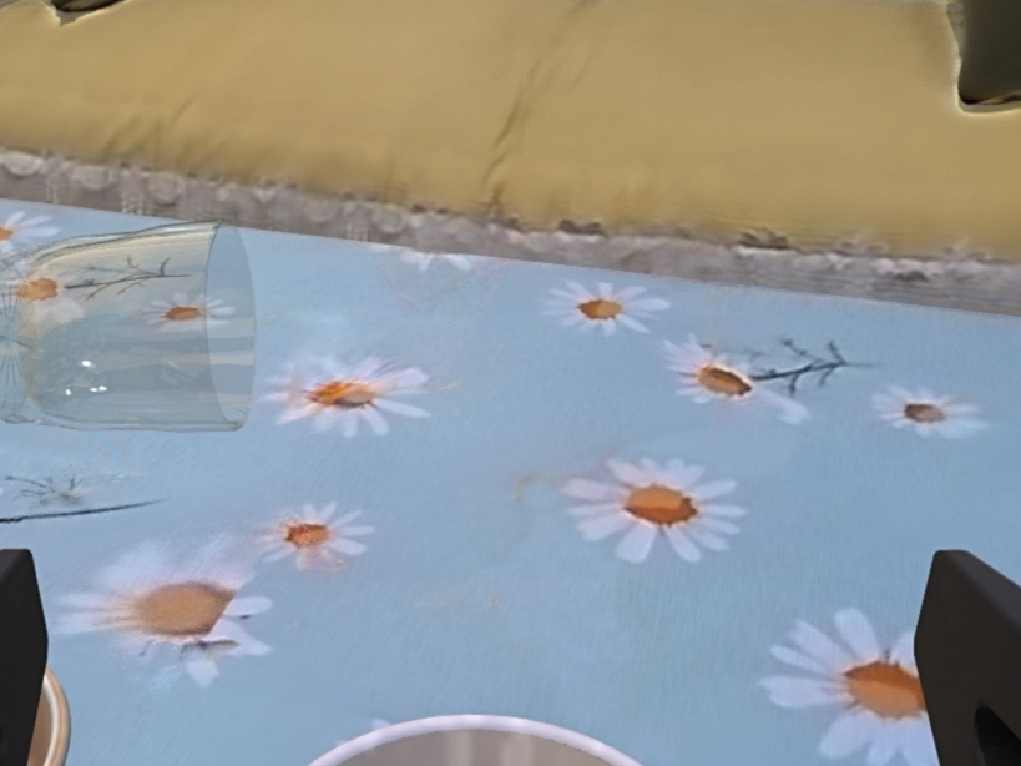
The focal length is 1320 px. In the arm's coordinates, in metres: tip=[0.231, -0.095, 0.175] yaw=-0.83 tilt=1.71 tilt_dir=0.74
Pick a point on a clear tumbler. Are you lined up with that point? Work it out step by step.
Clear tumbler: pixel (107, 361)
Going straight down, the gripper lands: below the image
Offset right in the image ≈ -0.119 m
Offset up in the image ≈ 0.301 m
Image right, in the arm's axes = (cos(yaw), sin(yaw)) = (cos(-0.83), sin(-0.83)) = (0.675, -0.738)
Image up, in the arm's axes = (-sin(yaw), cos(yaw)) = (0.738, 0.675)
Move = offset right × image right + offset up × image up = -0.119 × (0.675, -0.738) + 0.301 × (0.738, 0.675) = (0.142, 0.291) m
Goal = tip + move = (0.231, -0.095) + (0.142, 0.291) = (0.373, 0.196) m
Distance to move = √(0.142² + 0.291²) = 0.324 m
Lined up (within 0.02 m)? 0.324 ≥ 0.02, so no
